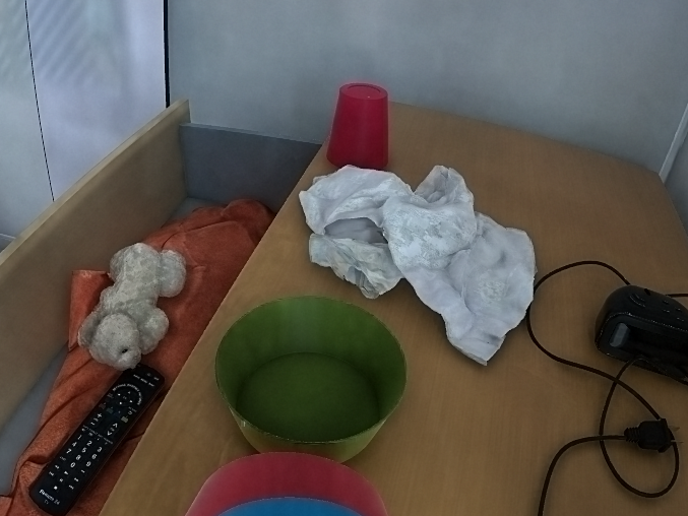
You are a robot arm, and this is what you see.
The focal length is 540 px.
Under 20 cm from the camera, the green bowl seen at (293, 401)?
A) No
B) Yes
A) No
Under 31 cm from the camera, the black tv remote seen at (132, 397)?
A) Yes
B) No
B) No
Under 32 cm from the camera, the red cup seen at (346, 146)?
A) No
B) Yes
A) No
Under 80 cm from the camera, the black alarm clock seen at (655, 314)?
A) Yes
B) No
A) Yes
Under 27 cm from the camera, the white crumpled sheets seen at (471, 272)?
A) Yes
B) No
B) No
